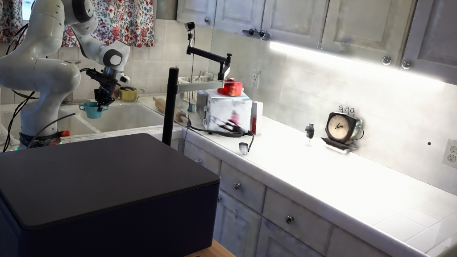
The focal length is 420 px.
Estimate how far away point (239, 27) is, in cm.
222.4
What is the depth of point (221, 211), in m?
2.013
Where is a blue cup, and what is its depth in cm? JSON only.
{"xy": [91, 109], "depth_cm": 203.8}
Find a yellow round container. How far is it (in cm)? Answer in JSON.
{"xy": [131, 93], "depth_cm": 247.9}
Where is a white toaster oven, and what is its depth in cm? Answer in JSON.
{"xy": [221, 120], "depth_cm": 209.8}
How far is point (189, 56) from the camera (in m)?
2.815
